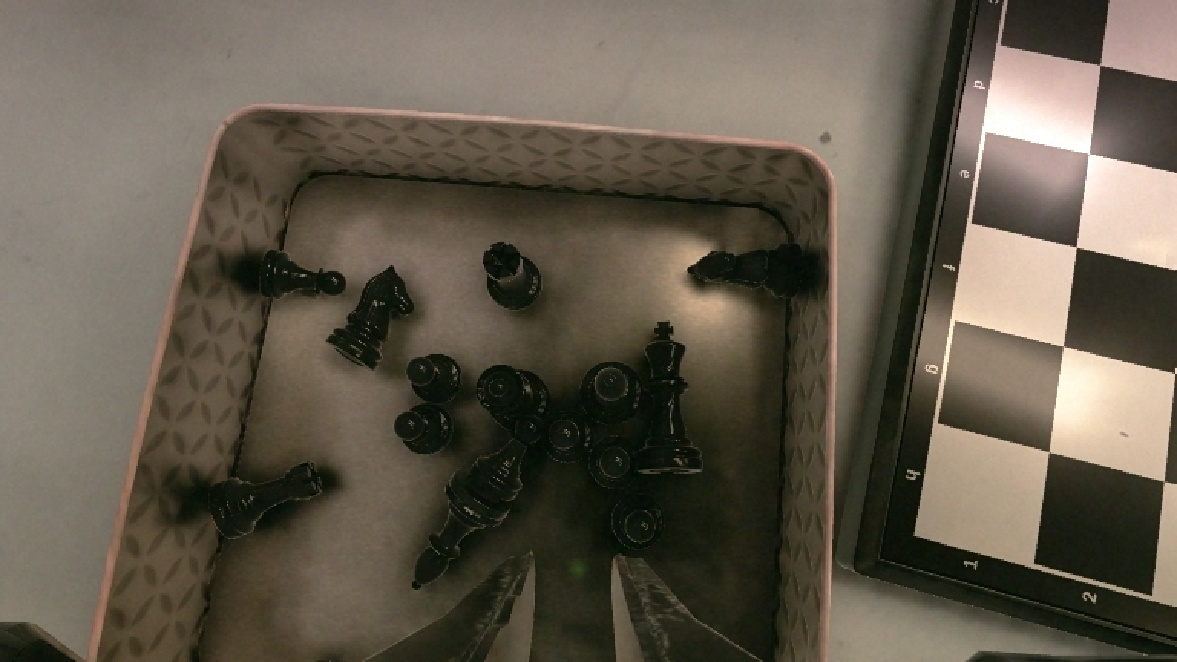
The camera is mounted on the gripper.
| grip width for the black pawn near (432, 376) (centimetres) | 1.6 |
